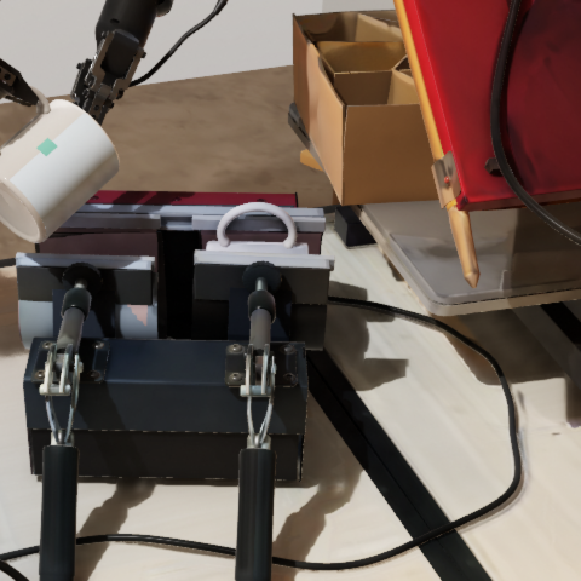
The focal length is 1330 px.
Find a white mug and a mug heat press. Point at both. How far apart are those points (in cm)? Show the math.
White mug: at (38, 166), depth ≈ 110.6 cm
Mug heat press: at (194, 361), depth ≈ 112.8 cm
Offset in the image plane ≈ 20.9 cm
Depth offset = 112.8 - 110.6 = 2.2 cm
Distance = √(offset in the image plane² + depth offset²) = √(20.9² + 2.2²) = 21.0 cm
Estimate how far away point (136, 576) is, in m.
1.07
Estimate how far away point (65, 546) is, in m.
1.04
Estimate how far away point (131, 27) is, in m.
1.22
